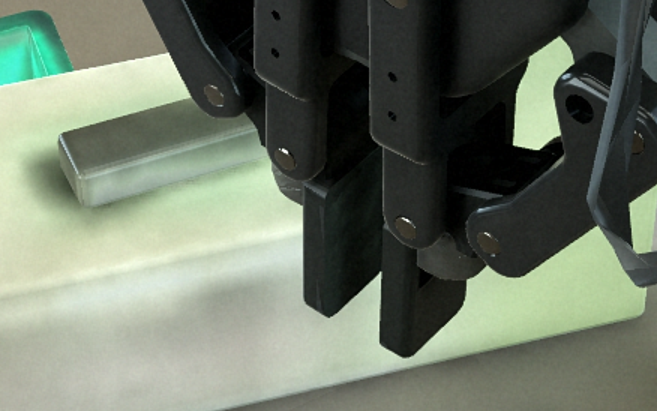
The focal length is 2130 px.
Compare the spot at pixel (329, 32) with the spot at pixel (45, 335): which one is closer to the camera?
the spot at pixel (329, 32)
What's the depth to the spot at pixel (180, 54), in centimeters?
about 41.4 centimetres
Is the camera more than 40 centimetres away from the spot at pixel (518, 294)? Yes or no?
yes
